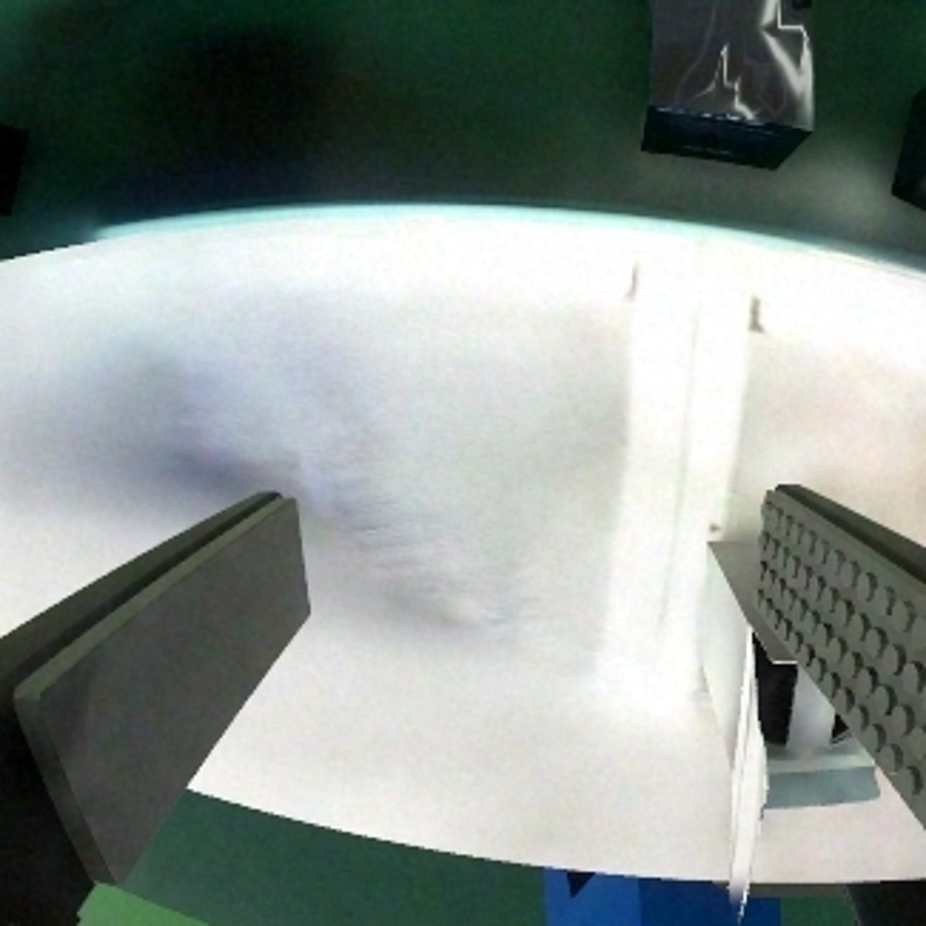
What is the depth gap between the gripper fingertips and the point at x=625, y=7, along the approach direction only, in centimeters?
23.2 centimeters.
Before approaching the point at x=625, y=7, how far must I move horizontally and vertically to be lined up, in centimeters?
5.3 centimeters to the right / 23.2 centimeters up.
